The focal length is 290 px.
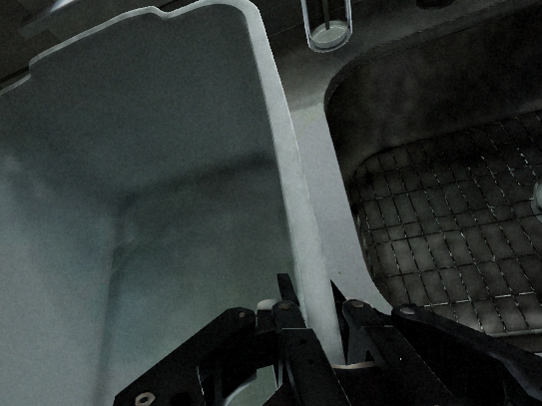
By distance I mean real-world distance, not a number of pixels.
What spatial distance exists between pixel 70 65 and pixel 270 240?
26.2 centimetres

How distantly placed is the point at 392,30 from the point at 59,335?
0.58m

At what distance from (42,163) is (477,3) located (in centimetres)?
59.5

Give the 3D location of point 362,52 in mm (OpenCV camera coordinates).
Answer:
(131, -217, 443)

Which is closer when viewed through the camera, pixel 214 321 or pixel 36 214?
pixel 214 321

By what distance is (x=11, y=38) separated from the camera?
490mm

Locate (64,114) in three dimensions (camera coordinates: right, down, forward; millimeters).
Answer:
(-226, -97, 309)

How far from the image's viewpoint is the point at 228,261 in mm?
328

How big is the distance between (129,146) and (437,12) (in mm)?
459

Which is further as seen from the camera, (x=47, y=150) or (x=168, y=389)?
(x=47, y=150)

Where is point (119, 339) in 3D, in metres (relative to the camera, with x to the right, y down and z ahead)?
(-0.176, 0.158, 0.319)

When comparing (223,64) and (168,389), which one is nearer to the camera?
(168,389)

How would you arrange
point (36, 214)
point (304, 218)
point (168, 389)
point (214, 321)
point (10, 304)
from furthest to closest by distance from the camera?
point (36, 214) → point (10, 304) → point (304, 218) → point (214, 321) → point (168, 389)

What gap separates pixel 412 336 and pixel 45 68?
358 mm

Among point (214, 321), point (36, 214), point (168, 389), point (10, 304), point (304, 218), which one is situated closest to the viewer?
point (168, 389)

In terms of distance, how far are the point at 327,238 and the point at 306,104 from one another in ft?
0.68

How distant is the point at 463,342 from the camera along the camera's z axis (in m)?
0.10

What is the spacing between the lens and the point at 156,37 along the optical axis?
0.856ft

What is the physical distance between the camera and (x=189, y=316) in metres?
0.31

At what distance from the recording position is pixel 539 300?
1.405 ft

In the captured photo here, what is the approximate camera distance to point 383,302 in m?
0.28

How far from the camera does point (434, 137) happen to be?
1.940 ft

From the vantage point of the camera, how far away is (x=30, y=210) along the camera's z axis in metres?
0.30
